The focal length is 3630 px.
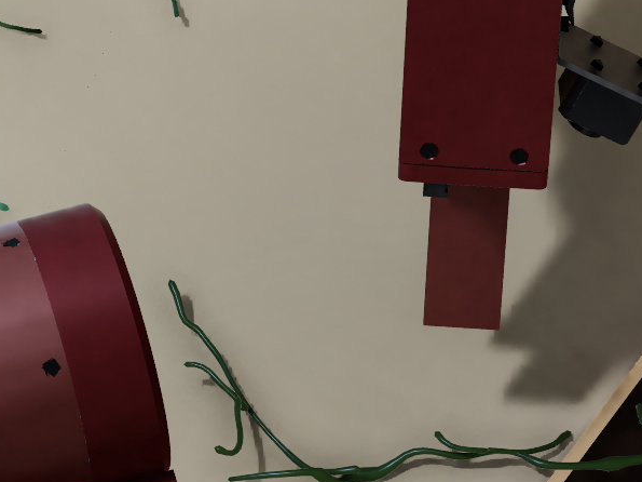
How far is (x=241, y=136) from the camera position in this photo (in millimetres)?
1236

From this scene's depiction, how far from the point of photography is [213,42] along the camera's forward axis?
1257 millimetres

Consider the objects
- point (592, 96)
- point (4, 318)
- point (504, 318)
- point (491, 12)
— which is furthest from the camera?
point (504, 318)

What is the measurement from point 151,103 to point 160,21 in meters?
0.035

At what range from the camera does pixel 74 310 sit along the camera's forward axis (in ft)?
2.364

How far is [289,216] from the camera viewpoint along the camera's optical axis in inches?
47.96

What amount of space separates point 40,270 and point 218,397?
0.459 meters

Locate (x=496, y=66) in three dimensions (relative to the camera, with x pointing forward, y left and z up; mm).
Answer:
(1015, -49, 49)

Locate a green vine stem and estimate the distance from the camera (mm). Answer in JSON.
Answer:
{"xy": [363, 476], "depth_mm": 1160}

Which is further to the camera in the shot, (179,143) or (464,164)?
(179,143)

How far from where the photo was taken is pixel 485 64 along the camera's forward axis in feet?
3.328

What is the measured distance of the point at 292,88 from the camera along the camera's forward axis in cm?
124.6

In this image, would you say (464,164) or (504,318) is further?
(504,318)

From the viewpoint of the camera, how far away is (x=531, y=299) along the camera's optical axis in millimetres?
1201

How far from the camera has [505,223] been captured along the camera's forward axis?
3.612 feet

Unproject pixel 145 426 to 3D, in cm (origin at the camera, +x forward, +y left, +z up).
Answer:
(72.6, 3.5, -3.7)

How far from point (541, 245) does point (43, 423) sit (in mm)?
510

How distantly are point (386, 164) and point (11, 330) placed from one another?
1.705 ft
